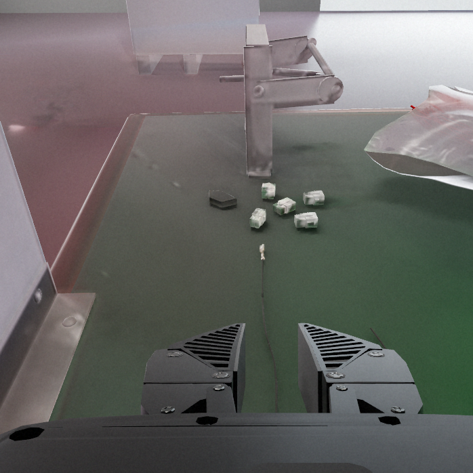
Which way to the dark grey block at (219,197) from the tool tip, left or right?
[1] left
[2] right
1
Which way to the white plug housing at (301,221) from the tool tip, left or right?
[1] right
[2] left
1
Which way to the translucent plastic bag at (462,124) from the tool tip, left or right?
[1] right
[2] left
1
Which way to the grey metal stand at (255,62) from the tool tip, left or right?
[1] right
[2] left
2
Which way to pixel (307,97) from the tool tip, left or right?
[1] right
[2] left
1
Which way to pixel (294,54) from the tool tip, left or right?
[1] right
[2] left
1
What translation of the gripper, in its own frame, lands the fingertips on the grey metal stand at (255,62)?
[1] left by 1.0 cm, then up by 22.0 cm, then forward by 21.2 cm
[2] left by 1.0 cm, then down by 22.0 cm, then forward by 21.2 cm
1
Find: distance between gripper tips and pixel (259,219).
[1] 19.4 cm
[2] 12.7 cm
1
